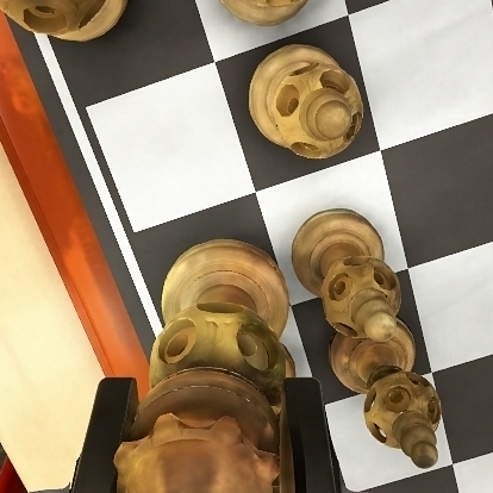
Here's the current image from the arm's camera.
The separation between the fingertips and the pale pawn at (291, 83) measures 8 cm.
